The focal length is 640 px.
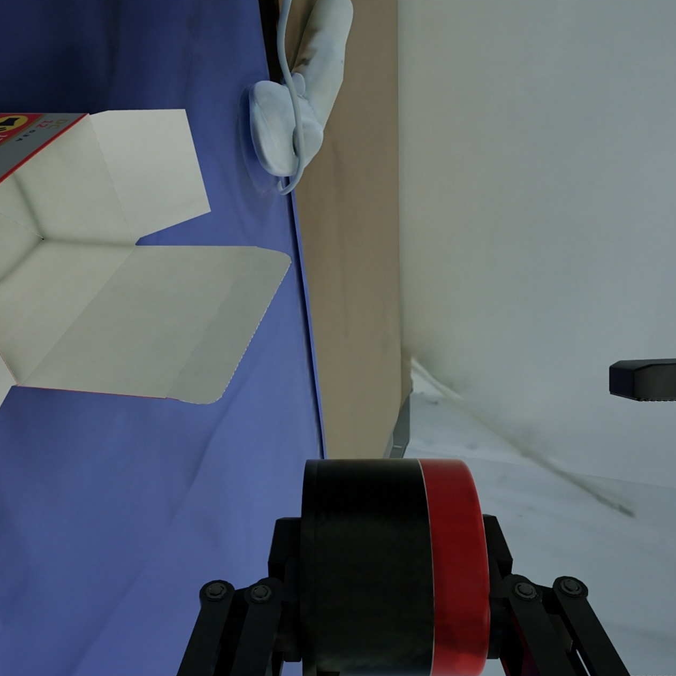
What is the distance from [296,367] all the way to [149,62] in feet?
1.114

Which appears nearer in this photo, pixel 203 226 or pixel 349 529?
pixel 349 529

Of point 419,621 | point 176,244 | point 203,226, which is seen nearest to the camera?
point 419,621

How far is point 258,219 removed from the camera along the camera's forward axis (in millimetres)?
494

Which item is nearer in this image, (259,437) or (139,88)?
(139,88)

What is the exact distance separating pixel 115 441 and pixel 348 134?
45.5 cm

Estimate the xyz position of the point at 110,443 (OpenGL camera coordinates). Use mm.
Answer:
(-121, -56, -340)

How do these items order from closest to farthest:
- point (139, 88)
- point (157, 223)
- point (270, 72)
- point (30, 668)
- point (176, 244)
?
point (157, 223), point (30, 668), point (139, 88), point (176, 244), point (270, 72)

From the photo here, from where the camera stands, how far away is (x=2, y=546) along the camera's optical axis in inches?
10.71

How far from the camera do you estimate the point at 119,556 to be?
35.9 cm

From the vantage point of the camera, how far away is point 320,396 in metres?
0.669

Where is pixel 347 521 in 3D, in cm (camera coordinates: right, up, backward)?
(0.2, -4.1, -14.3)

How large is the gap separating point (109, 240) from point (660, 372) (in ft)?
0.696

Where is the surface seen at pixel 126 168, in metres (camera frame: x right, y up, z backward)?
(-0.081, 0.065, -0.246)

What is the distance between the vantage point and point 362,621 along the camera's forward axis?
0.137m

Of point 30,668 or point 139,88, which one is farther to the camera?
point 139,88

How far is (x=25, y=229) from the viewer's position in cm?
26.5

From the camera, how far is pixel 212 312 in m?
0.220

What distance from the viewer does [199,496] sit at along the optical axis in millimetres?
448

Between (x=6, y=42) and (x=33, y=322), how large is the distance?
0.111 meters

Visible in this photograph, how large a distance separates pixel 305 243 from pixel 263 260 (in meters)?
0.336

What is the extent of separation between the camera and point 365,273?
32.72 inches

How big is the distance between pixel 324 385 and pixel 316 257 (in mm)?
145
